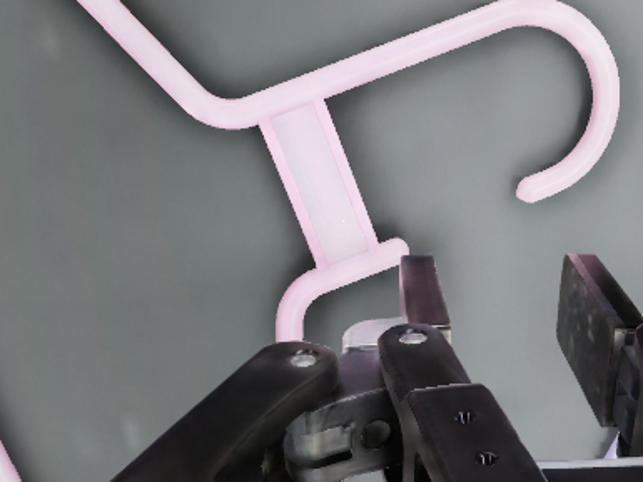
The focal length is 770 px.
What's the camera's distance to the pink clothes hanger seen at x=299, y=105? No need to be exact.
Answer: Looks like 20 cm.
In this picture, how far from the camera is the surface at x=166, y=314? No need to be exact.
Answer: 22 cm.
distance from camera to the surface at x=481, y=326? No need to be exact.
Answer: About 22 cm from the camera.
